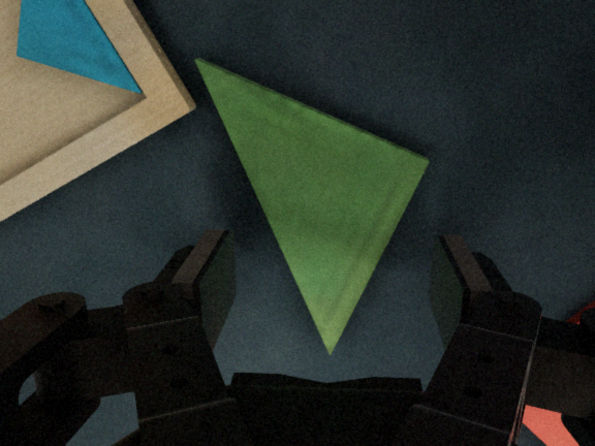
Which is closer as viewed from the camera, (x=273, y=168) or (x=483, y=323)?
(x=483, y=323)

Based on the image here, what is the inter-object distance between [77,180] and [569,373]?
0.467 ft

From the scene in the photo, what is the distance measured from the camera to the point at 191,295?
4.80 inches

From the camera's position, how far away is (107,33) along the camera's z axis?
0.145 meters

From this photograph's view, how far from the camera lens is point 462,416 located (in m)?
0.070

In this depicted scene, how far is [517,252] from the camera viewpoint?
0.164 metres

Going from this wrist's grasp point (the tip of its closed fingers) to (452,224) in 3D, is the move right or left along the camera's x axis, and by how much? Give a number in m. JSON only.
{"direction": "right", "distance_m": 0.037}

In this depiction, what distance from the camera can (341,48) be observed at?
148 millimetres

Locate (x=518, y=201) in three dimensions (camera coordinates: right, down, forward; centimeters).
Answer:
(6.5, -0.6, 15.9)

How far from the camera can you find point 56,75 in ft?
0.507

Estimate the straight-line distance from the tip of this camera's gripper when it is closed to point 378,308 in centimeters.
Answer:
3.0

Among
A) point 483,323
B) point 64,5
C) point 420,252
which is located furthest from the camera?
point 420,252

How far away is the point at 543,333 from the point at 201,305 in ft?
0.239

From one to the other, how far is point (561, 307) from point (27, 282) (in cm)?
17.3

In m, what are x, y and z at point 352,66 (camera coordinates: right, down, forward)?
(0.015, -0.043, 0.150)

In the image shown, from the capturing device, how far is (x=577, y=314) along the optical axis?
168mm

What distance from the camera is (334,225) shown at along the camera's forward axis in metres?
0.161

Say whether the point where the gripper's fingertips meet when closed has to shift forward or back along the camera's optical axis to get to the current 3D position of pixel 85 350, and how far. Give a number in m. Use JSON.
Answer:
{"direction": "back", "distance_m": 0.046}

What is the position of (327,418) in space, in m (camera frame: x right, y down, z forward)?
(0.004, 0.029, 0.079)

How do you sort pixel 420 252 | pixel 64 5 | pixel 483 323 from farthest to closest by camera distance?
pixel 420 252 → pixel 64 5 → pixel 483 323

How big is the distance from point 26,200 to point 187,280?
0.072 metres

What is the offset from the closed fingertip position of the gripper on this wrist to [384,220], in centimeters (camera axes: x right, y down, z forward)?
(1.6, -1.3, 0.4)

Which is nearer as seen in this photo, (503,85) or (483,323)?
(483,323)

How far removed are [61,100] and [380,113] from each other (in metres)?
0.090

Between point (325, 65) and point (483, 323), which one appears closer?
point (483, 323)

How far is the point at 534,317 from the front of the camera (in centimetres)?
10.3

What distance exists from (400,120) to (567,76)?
0.153 ft
